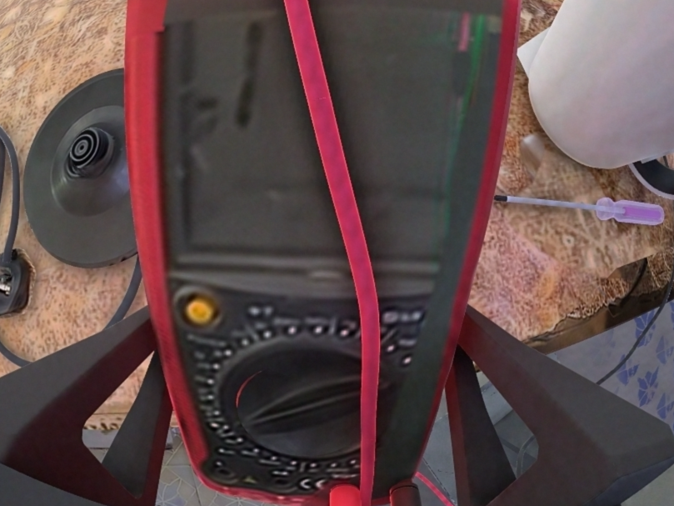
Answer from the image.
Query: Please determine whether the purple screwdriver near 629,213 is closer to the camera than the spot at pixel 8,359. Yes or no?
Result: no
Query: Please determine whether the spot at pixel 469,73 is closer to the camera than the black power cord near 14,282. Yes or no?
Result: yes
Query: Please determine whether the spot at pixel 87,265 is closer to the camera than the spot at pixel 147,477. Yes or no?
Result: no
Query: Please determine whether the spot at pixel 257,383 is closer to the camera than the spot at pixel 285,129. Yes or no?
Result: no
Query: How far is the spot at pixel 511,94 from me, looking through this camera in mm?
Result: Maybe 65 millimetres.
